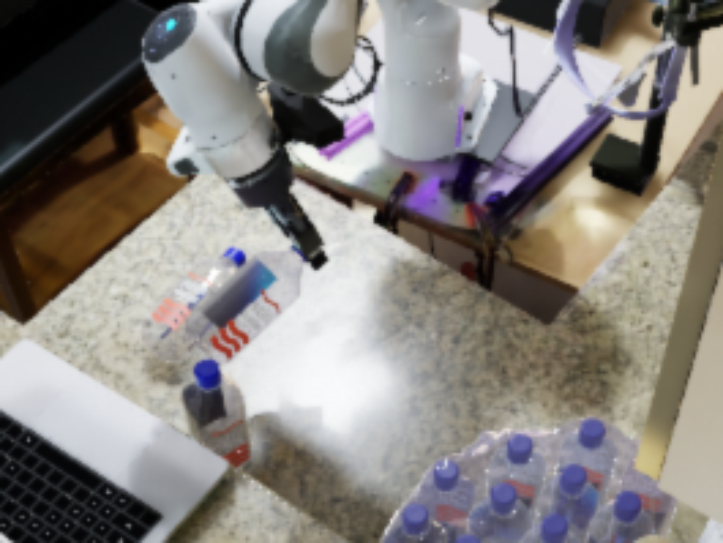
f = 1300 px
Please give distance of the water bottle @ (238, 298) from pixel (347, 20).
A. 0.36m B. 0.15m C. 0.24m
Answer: A
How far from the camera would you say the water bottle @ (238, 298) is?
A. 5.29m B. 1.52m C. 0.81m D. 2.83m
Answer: B
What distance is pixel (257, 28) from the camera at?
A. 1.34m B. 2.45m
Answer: A
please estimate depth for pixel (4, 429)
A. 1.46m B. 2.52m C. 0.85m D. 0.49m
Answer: A
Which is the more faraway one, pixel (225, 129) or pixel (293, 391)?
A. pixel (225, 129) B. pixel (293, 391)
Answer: B
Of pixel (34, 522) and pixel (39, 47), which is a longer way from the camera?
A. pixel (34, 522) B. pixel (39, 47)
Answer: B
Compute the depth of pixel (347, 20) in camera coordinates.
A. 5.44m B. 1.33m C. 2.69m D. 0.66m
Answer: B
